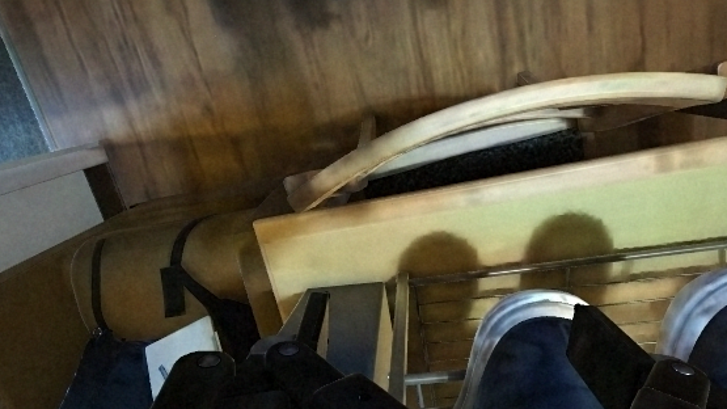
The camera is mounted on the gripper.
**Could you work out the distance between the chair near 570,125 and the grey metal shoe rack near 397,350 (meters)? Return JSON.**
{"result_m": 0.592}

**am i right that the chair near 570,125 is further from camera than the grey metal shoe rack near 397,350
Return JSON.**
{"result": true}

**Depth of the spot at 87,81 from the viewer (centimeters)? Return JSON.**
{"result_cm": 137.9}

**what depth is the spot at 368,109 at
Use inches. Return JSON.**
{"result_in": 51.6}

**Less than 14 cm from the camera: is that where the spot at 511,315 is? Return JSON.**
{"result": false}

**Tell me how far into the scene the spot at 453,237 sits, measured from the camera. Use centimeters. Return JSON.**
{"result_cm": 59.6}

